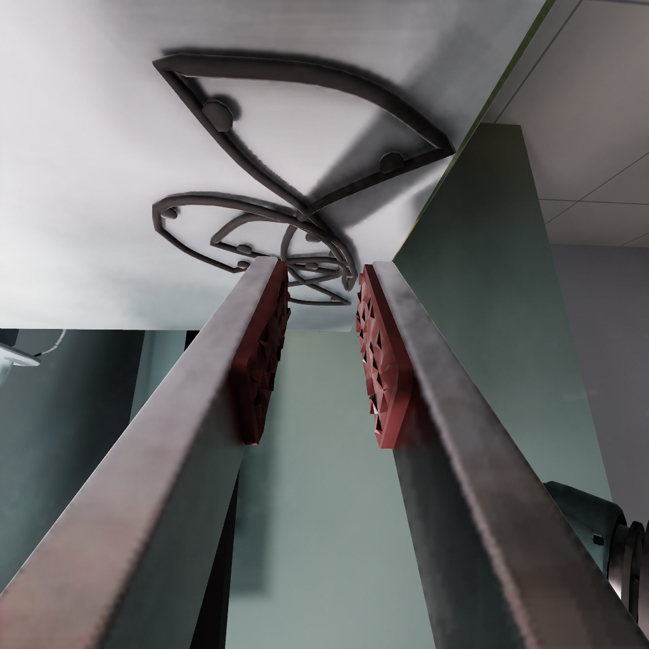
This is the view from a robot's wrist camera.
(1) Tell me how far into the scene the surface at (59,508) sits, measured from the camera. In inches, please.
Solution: 20.8 in from the camera.
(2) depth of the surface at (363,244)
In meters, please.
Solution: Its depth is about 0.104 m.
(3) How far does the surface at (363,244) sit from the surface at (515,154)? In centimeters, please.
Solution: ~101.7 cm
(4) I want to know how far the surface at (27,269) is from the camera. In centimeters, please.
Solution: About 12.5 cm.
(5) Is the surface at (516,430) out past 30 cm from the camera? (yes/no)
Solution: Yes
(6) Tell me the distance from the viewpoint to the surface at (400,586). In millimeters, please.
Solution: Approximately 518 mm.
